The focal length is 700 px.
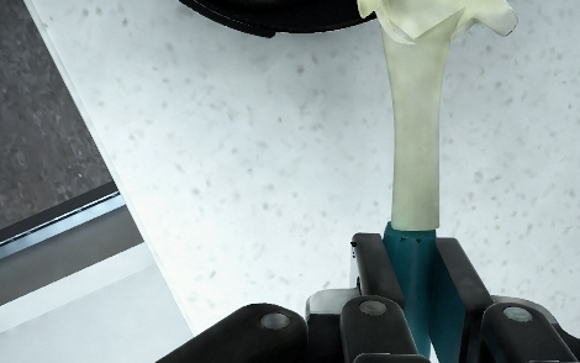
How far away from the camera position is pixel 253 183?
28.7 cm

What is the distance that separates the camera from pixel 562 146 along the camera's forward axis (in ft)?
1.017

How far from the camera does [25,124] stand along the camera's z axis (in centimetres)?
110.6

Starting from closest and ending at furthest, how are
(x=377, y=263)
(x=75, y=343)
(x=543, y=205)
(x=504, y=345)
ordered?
1. (x=504, y=345)
2. (x=377, y=263)
3. (x=543, y=205)
4. (x=75, y=343)

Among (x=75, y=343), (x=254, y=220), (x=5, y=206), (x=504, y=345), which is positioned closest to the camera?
(x=504, y=345)

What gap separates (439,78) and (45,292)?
0.867ft

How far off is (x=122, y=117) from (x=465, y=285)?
169mm

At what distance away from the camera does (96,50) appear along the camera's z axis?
26.3cm

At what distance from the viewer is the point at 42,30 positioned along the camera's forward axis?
258 millimetres

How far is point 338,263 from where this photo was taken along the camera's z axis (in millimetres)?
303

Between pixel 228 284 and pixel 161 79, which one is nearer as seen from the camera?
pixel 161 79

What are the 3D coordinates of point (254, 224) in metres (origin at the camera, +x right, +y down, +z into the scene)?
(-0.015, 0.018, 0.292)

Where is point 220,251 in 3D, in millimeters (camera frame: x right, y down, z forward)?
(-29, 29, 292)

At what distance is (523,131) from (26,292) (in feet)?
0.826

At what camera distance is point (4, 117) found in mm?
1098

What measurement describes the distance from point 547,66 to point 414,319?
176 mm

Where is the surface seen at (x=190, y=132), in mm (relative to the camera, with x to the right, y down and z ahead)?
(-39, -19, 278)

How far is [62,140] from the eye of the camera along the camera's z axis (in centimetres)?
112.3

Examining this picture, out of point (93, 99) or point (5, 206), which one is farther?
point (5, 206)

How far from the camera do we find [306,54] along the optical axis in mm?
279

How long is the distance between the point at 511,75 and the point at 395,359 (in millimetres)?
221

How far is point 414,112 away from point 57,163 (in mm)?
1058
